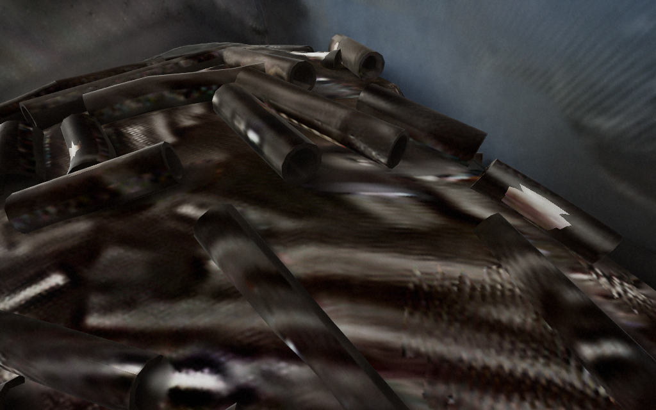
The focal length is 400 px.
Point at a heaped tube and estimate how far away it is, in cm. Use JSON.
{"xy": [560, 299], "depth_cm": 11.6}
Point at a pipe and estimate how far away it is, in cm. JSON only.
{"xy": [40, 202], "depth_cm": 12.9}
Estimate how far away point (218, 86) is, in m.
0.174
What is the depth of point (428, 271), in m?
0.120
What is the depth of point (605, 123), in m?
0.159
